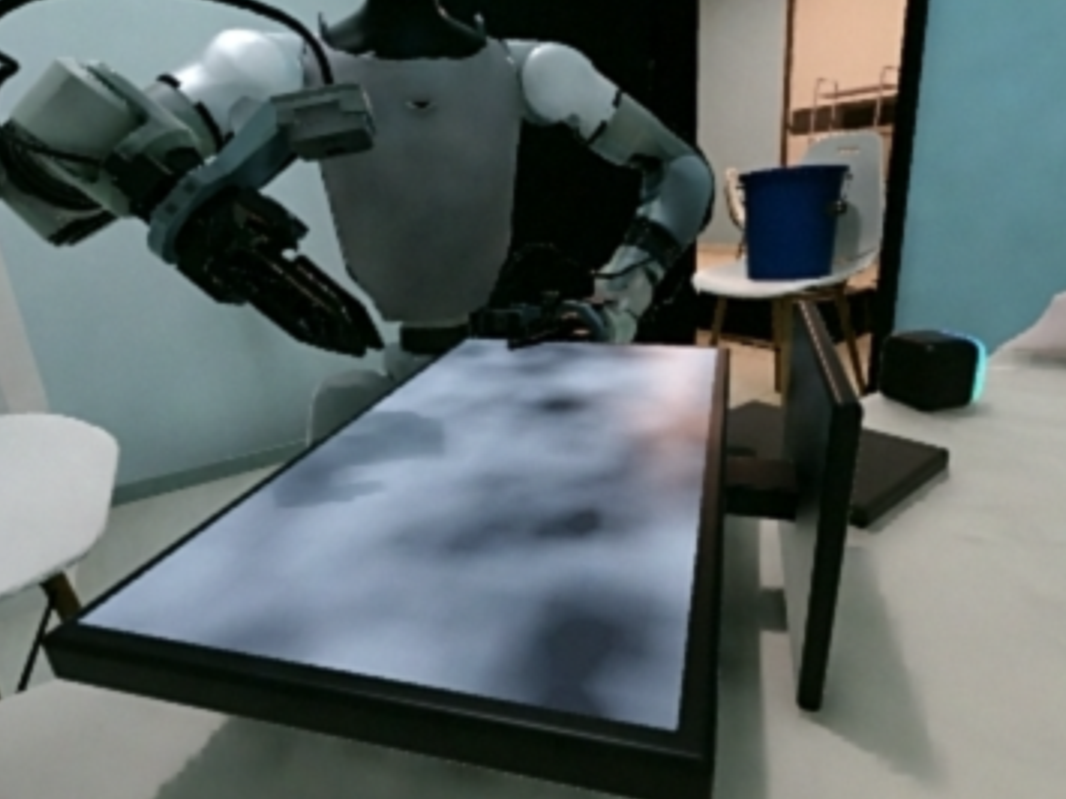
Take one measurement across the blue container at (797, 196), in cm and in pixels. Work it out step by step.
Actual span ≈ 24.1 cm
Edges: (744, 223), (837, 223)
Span in pixels = 837 - 744 = 93 px
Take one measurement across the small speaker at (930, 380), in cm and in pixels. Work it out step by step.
Actual span ≈ 8.6 cm
Edges: (930, 330), (930, 411)
Span in pixels = 411 - 330 = 81 px
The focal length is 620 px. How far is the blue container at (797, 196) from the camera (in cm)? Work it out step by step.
Distance = focal length × actual span / span in pixels = 620 × 24.1 / 93 = 160.7 cm
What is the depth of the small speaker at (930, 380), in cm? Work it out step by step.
Distance = focal length × actual span / span in pixels = 620 × 8.6 / 81 = 65.8 cm
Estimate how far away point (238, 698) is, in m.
0.216
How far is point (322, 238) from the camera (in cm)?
170.5
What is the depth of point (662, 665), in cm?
21.0
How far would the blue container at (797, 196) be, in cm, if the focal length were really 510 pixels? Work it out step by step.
Distance = focal length × actual span / span in pixels = 510 × 24.1 / 93 = 132.2 cm
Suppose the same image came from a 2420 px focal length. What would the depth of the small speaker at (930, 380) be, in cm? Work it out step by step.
Distance = focal length × actual span / span in pixels = 2420 × 8.6 / 81 = 256.9 cm
